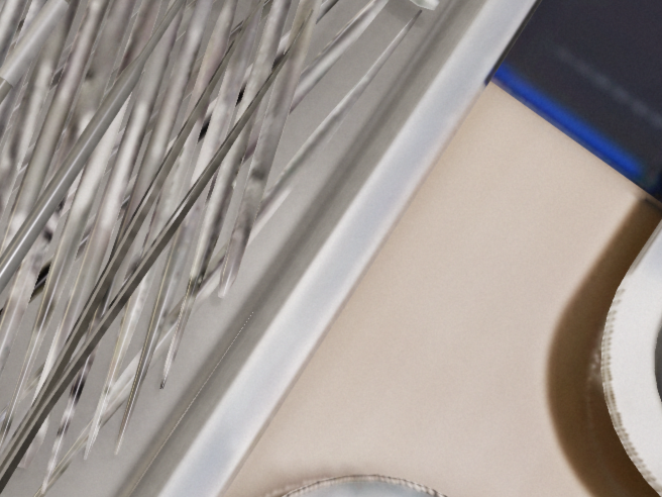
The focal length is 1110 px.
Query: Quick one: depth of the surface at (381, 125)? (in metres) Use a full sentence.
Result: From the lens, the surface at (381, 125) is about 0.304 metres away.
Query: Quick one: depth of the surface at (56, 444)? (in metres) Use a full sentence.
Result: From the lens, the surface at (56, 444) is about 0.265 metres away.
Query: Quick one: depth of the surface at (83, 236)? (in metres) Use a full sentence.
Result: From the lens, the surface at (83, 236) is about 0.283 metres away.
Query: Quick one: depth of the surface at (84, 331)? (in metres) Use a full sentence.
Result: From the lens, the surface at (84, 331) is about 0.268 metres away.
Query: Quick one: depth of the surface at (294, 368)? (in metres) Use a full sentence.
Result: From the lens, the surface at (294, 368) is about 0.257 metres away.
